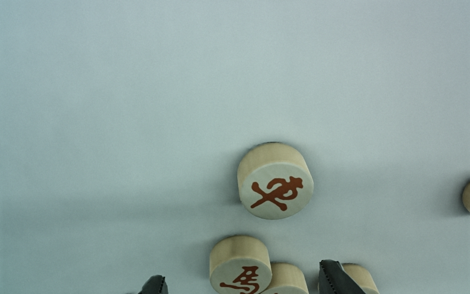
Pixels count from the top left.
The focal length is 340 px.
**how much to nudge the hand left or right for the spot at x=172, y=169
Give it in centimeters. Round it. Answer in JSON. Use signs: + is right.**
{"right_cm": -2}

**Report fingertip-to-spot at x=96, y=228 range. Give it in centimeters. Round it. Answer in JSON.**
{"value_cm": 7}

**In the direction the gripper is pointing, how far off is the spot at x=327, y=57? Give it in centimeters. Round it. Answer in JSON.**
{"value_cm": 4}

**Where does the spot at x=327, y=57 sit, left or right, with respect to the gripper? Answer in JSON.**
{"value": "right"}

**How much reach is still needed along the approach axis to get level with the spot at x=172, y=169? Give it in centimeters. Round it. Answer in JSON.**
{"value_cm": 4}

